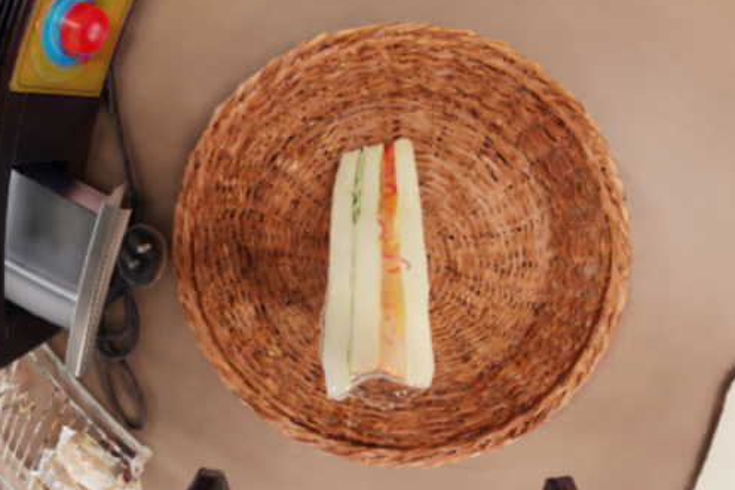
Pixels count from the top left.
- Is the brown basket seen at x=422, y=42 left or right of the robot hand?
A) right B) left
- A) right
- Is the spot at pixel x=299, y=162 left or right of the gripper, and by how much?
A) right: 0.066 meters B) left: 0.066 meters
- B) left: 0.066 meters
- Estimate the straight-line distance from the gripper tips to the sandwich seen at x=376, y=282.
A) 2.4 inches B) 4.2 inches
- B) 4.2 inches
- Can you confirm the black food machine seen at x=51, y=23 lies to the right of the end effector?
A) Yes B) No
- B) No
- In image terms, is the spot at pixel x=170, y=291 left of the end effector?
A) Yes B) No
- A) Yes
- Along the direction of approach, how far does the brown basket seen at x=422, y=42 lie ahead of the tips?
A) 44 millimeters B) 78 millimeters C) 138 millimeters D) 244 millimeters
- C) 138 millimeters
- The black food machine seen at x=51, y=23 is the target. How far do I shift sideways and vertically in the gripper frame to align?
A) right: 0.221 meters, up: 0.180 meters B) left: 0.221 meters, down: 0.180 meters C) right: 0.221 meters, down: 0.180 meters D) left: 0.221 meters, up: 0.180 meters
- D) left: 0.221 meters, up: 0.180 meters
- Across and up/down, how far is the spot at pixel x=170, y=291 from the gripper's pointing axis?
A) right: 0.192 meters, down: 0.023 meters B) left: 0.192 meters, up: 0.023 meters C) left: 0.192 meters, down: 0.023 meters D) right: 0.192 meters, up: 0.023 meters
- C) left: 0.192 meters, down: 0.023 meters
